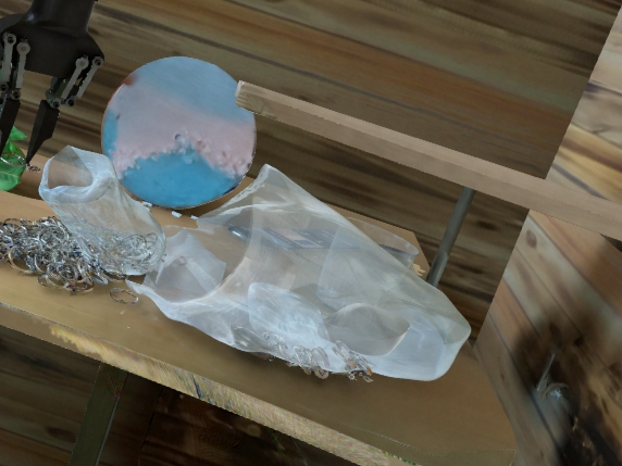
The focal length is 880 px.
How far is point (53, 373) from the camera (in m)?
1.39
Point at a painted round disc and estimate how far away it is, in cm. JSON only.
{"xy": [204, 142], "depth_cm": 98.5}
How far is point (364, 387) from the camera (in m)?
0.71
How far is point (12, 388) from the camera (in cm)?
139.5
